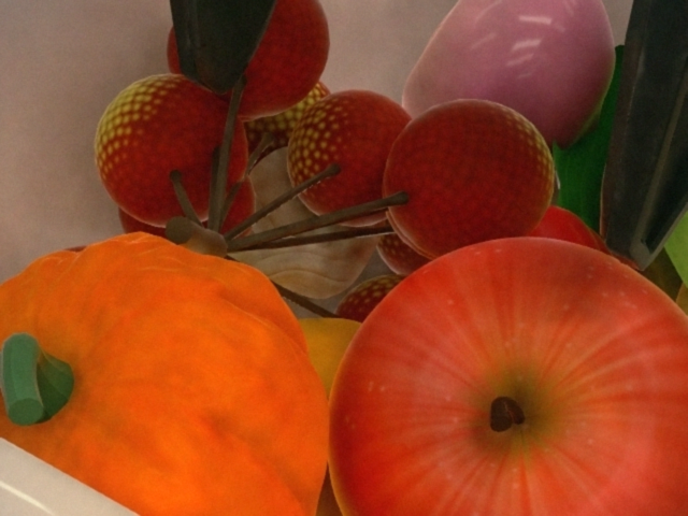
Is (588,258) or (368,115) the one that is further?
(368,115)

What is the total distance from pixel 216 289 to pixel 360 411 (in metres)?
0.037

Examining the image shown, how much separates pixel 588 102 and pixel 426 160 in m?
0.129

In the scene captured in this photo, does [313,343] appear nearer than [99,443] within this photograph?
No

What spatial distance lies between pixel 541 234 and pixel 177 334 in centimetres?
16.3

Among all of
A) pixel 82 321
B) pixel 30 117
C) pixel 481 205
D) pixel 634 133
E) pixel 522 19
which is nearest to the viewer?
pixel 634 133

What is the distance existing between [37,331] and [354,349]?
2.30 inches

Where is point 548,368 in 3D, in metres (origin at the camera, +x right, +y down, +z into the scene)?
(0.036, 0.020, 0.241)

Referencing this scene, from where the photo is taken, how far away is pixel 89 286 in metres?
0.235

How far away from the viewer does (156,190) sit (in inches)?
12.47

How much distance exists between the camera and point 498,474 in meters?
0.235

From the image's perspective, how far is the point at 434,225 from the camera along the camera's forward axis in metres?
0.297

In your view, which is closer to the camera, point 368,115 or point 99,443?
point 99,443

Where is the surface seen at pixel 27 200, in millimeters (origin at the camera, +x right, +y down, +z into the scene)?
(-80, -14, 341)

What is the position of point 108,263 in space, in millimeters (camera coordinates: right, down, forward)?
(-41, 1, 236)

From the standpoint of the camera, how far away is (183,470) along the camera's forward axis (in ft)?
0.685

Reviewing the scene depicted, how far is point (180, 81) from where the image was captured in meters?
0.323

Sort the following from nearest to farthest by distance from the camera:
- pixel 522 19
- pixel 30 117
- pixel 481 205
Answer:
pixel 481 205, pixel 30 117, pixel 522 19

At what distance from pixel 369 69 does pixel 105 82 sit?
12.8 centimetres

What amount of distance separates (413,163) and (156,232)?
3.44 inches

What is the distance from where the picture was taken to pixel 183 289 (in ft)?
0.739

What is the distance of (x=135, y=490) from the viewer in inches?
8.14

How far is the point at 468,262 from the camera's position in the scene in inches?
9.85
